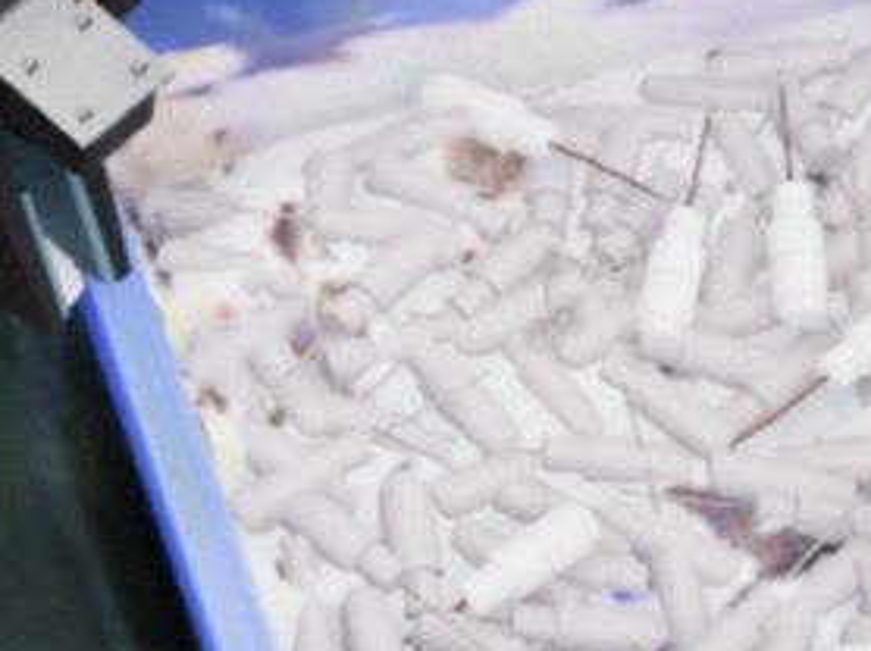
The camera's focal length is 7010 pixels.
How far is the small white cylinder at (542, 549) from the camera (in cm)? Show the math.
Real span ~ 3.9 cm
Opposite edges: (453, 609), (593, 516)
Span in the image = sqrt((593 - 453)**2 + (609 - 516)**2) = 168 px
Depth = focal length * real span / span in the image = 7010 * 3.9 / 168 = 162.7 cm
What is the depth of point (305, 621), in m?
1.623
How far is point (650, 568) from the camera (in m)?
1.635
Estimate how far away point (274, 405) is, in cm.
164.5
